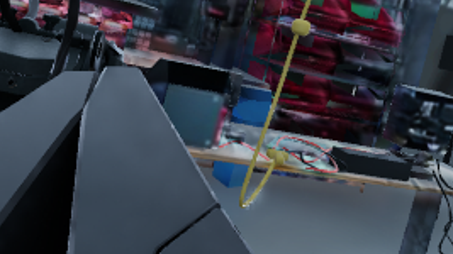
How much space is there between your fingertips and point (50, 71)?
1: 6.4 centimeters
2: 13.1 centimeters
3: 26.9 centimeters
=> 3
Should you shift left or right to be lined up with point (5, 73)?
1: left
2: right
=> 1
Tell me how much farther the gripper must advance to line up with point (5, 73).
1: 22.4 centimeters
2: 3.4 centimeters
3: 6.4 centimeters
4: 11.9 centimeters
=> 1
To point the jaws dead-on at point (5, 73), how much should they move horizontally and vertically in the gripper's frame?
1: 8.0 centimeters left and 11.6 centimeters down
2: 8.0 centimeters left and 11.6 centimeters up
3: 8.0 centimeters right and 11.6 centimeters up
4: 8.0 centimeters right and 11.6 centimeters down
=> 1
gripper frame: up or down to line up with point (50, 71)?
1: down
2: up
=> 1
